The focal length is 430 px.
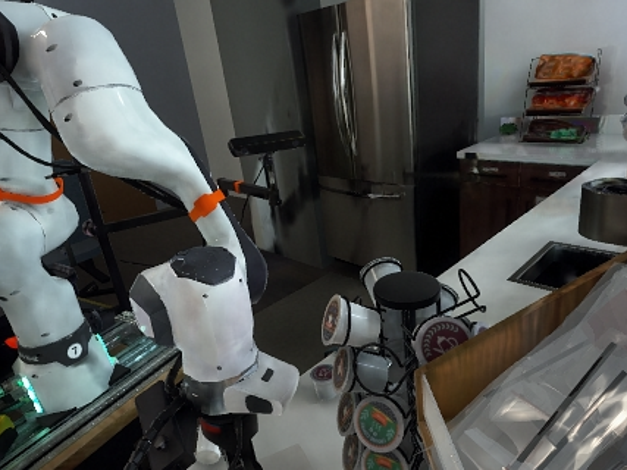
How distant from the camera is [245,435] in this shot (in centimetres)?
51.7

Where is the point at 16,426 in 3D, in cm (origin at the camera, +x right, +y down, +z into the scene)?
(-54.2, 35.0, 79.4)

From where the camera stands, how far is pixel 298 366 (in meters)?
2.252

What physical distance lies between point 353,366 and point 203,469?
1.344 ft

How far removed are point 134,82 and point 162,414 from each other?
39.5 cm

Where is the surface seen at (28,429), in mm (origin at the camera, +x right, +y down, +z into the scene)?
(-518, 354, 789)

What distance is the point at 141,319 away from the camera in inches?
20.02

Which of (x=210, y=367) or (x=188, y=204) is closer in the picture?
(x=210, y=367)

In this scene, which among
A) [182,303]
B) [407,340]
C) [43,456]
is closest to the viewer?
[407,340]

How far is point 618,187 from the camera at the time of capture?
77.6 cm

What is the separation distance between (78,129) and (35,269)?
341mm

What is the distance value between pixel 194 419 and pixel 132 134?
339 mm

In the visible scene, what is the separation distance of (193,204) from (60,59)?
224mm

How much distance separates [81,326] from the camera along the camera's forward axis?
0.814 meters

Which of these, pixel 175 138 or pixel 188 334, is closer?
pixel 188 334

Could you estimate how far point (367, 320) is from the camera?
0.414 metres

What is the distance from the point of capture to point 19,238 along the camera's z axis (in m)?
0.691

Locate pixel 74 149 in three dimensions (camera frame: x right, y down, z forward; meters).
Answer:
(-0.284, -0.102, 0.514)

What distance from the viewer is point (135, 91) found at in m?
0.535

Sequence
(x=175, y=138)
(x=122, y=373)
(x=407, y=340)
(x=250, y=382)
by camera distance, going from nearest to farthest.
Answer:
(x=407, y=340)
(x=250, y=382)
(x=175, y=138)
(x=122, y=373)

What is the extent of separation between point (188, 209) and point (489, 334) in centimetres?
43.4

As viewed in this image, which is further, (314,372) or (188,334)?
(314,372)

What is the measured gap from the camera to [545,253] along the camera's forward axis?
1.197 meters
